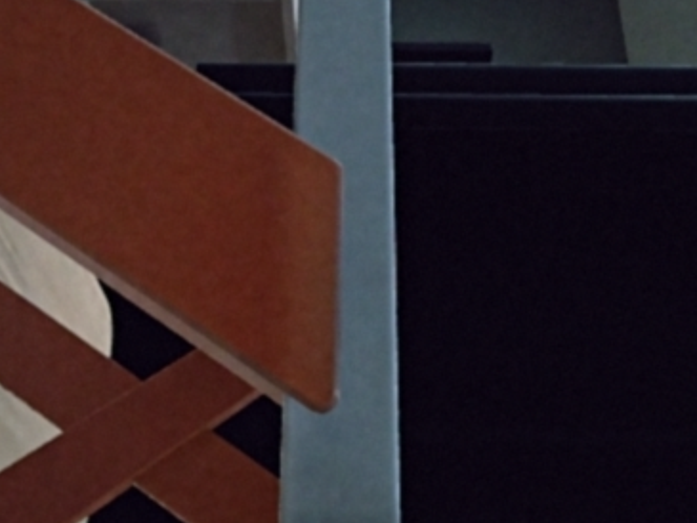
quick q: the point at [505, 449] under 200 cm from the cam? Answer yes or no.
Answer:
yes
How far does the camera sit from the point at [268, 138] (centimetres)?
Answer:
12.6
Give me the direct distance from the point at [268, 138] to the point at [180, 96]. Report lengths in centimetres.
Answer:
1.4
What distance separates the point at [505, 449] from the point at [466, 357] (centimetres)?
Answer:
17.1
